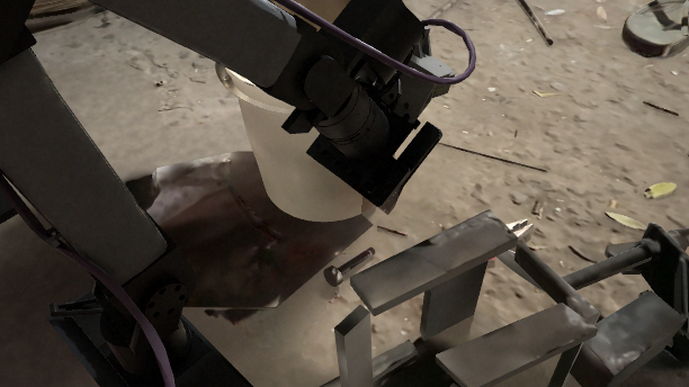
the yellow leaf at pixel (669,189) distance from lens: 90.3 centimetres
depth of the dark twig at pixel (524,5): 126.9 centimetres
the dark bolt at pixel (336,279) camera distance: 79.8 centimetres
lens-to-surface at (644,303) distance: 62.3 centimetres
